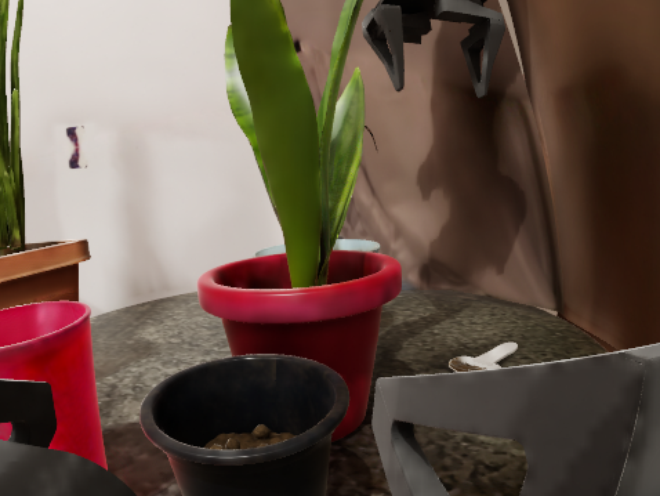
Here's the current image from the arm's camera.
- 3D dist the green snake plant at <309, 201> to the spot at pixel <470, 493>: 20.7 cm.
- closer one (the spot at pixel <541, 351>, the spot at pixel <307, 172>): The spot at pixel <307, 172>.
- depth to the green snake plant at <309, 201>: 25.5 cm.
